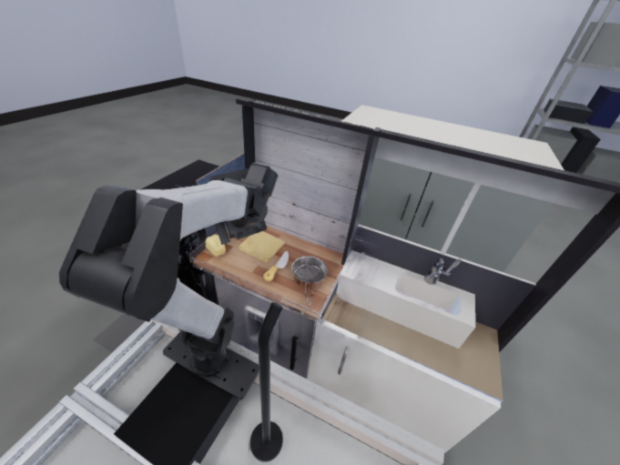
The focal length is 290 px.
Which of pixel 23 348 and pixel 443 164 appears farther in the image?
pixel 23 348

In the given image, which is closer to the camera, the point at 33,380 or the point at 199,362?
the point at 199,362

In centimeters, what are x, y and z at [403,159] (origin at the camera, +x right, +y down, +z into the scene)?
(21.6, -17.0, 65.3)

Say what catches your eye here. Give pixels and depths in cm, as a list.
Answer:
- yellow cloth (266, 246): 87.7 cm
- silver metal pan (311, 270): 82.0 cm

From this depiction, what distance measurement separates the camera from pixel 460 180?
115.0 centimetres

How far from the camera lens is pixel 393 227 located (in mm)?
1404

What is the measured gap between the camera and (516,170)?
0.57m

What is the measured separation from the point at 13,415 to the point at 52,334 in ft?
0.95

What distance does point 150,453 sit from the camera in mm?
474

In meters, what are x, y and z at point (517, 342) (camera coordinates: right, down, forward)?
(0.931, 0.490, 1.301)

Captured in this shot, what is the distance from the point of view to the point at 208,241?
0.82 metres

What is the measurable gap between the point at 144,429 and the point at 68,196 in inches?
77.26

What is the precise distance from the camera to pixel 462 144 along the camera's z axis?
1190 millimetres

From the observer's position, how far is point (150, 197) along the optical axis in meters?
0.31

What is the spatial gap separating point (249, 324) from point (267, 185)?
509 mm

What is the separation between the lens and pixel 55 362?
42.10 inches

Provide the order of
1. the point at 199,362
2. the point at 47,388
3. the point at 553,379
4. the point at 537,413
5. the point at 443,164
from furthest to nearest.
the point at 553,379, the point at 537,413, the point at 47,388, the point at 443,164, the point at 199,362

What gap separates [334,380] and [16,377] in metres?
1.12
